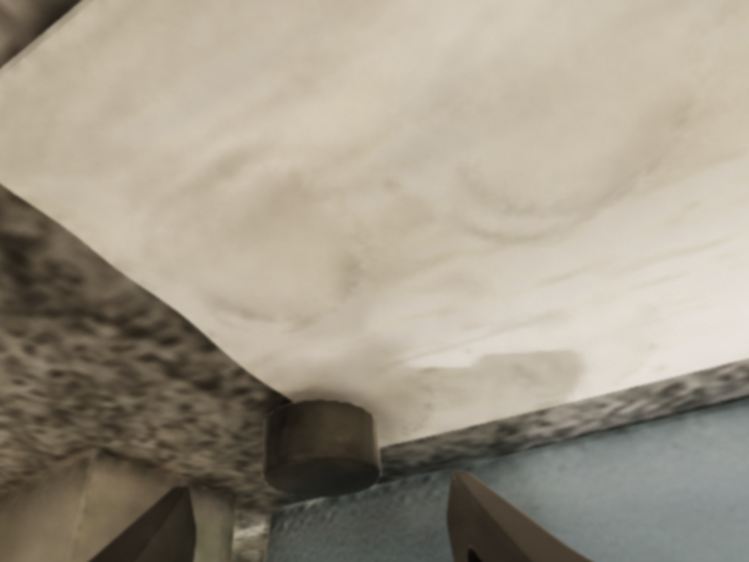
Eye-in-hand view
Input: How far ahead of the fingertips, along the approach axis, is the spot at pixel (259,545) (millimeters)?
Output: 74
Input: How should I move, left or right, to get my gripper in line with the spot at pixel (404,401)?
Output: right
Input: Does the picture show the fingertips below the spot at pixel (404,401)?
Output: yes
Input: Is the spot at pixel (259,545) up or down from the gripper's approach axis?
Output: down
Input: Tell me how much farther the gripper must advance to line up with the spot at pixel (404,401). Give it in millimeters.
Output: 13
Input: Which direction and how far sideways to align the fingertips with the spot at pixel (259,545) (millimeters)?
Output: left by 22
